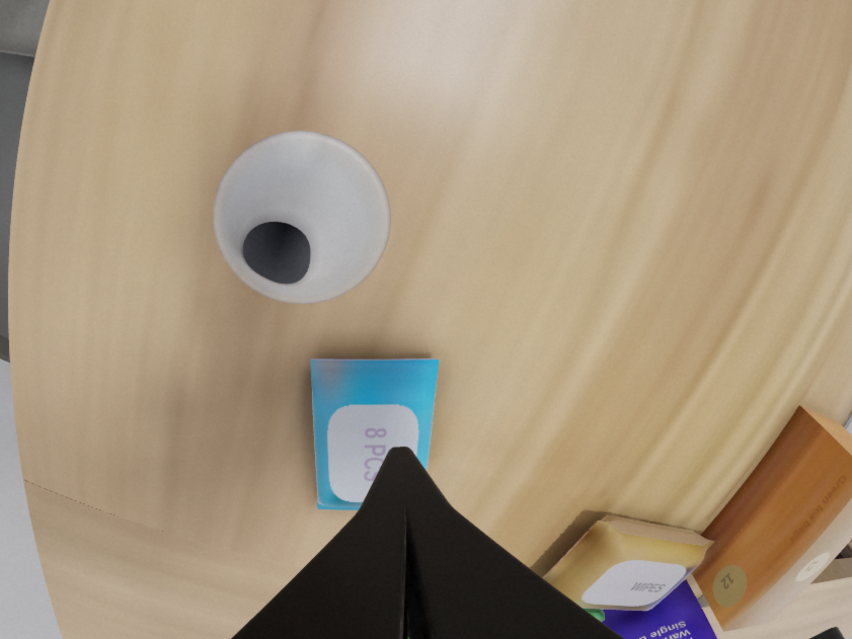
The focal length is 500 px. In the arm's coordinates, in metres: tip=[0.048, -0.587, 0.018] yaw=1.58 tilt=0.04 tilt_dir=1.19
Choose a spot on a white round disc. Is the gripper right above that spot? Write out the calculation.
White round disc: at (289, 191)
Spot straight below the gripper: (381, 299)
Error right in the picture ≈ -0.033 m
Error up in the picture ≈ 0.046 m
Picture right, in the arm's axes = (cos(yaw), sin(yaw)) = (cos(1.58), sin(1.58)) = (-0.009, 1.000)
Picture up, in the arm's axes = (-sin(yaw), cos(yaw)) = (-1.000, -0.009)
Move = error right * picture right + error up * picture up = -0.033 * (-0.009, 1.000) + 0.046 * (-1.000, -0.009) = (-0.046, -0.033) m
New position = tip + move = (0.048, -0.587) + (-0.046, -0.033) = (0.002, -0.620) m
Distance to move = sqrt((-0.046)^2 + (-0.033)^2) = 0.057 m
Lined up (within 0.02 m)? 0.057 >= 0.02, so no
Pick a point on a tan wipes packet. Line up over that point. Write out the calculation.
Tan wipes packet: at (635, 568)
Spot straight below the gripper: (381, 299)
Error right in the picture ≈ 0.147 m
Error up in the picture ≈ -0.174 m
Picture right, in the arm's axes = (cos(yaw), sin(yaw)) = (cos(1.58), sin(1.58)) = (-0.009, 1.000)
Picture up, in the arm's axes = (-sin(yaw), cos(yaw)) = (-1.000, -0.009)
Move = error right * picture right + error up * picture up = 0.147 * (-0.009, 1.000) + (-0.174) * (-1.000, -0.009) = (0.173, 0.149) m
New position = tip + move = (0.048, -0.587) + (0.173, 0.149) = (0.221, -0.438) m
Distance to move = sqrt(0.173^2 + 0.149^2) = 0.228 m
Lined up before the move (within 0.02 m)? 0.228 >= 0.02, so no
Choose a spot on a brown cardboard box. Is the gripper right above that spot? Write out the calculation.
Brown cardboard box: at (748, 585)
Spot straight below the gripper: (381, 299)
Error right in the picture ≈ 0.230 m
Error up in the picture ≈ -0.190 m
Picture right, in the arm's axes = (cos(yaw), sin(yaw)) = (cos(1.58), sin(1.58)) = (-0.009, 1.000)
Picture up, in the arm's axes = (-sin(yaw), cos(yaw)) = (-1.000, -0.009)
Move = error right * picture right + error up * picture up = 0.230 * (-0.009, 1.000) + (-0.190) * (-1.000, -0.009) = (0.188, 0.232) m
New position = tip + move = (0.048, -0.587) + (0.188, 0.232) = (0.236, -0.355) m
Distance to move = sqrt(0.188^2 + 0.232^2) = 0.299 m
Lined up (within 0.02 m)? 0.299 >= 0.02, so no
